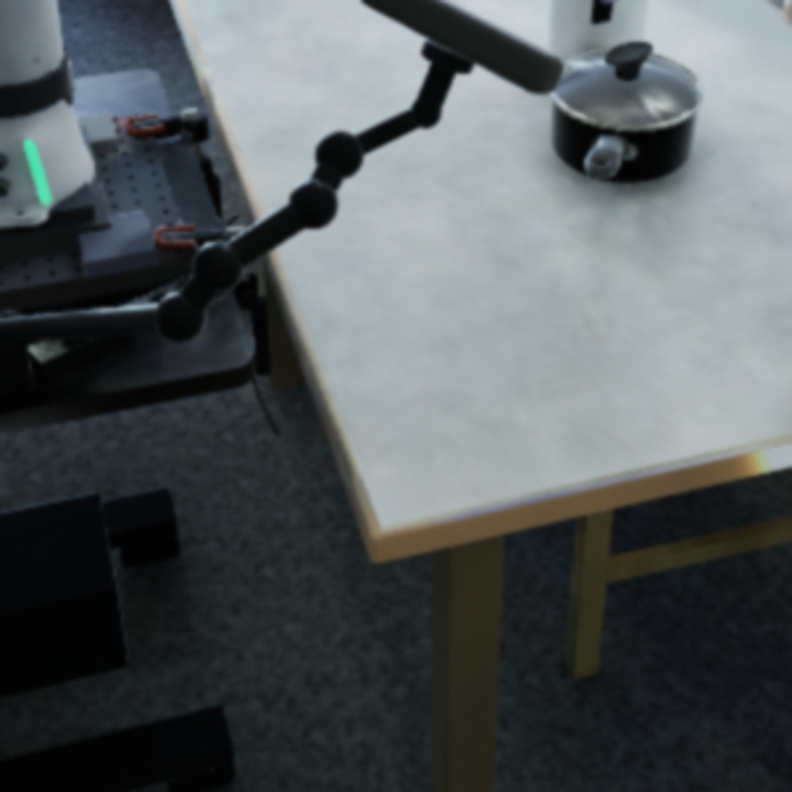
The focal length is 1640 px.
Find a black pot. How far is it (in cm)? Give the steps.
Pixel: (609, 146)
Endpoints: (550, 141), (691, 151)
Span in the image = sqrt((691 - 550)**2 + (151 - 141)**2) = 141 px
Actual span ~ 15.7 cm
Distance from the camera = focal length * actual span / span in the image = 1640 * 15.7 / 141 = 182.6 cm
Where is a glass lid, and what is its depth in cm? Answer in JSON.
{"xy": [614, 82], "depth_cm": 179.2}
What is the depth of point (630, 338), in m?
1.582
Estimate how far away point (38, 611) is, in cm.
194.6
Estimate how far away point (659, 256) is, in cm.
169.4
